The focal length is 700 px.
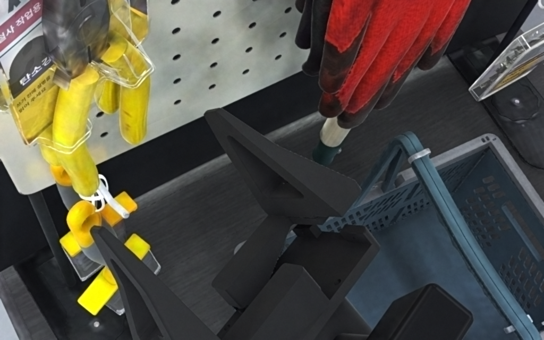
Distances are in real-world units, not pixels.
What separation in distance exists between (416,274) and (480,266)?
0.267 meters

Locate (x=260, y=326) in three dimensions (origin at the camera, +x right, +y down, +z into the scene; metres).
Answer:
(-0.005, 0.068, 0.305)

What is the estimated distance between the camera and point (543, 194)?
86.5 cm

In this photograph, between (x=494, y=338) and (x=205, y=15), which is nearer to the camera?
(x=205, y=15)

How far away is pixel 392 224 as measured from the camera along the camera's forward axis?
0.817 metres

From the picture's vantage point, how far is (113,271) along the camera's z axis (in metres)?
0.314

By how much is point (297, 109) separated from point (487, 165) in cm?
23.4

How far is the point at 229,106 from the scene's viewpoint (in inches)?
28.75

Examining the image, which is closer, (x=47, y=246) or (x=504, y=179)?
(x=504, y=179)

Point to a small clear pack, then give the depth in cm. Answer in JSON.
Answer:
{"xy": [512, 67], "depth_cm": 54.5}

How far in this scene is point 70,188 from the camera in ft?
1.451

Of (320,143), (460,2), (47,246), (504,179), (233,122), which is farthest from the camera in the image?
(47,246)

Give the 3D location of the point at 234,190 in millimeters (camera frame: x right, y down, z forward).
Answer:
(-44, 25, 821)

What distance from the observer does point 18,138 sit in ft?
1.452

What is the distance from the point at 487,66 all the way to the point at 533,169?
0.149 meters

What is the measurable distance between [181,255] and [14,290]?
180 mm

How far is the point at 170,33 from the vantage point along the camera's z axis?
1.429 ft

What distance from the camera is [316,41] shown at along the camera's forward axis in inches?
14.79
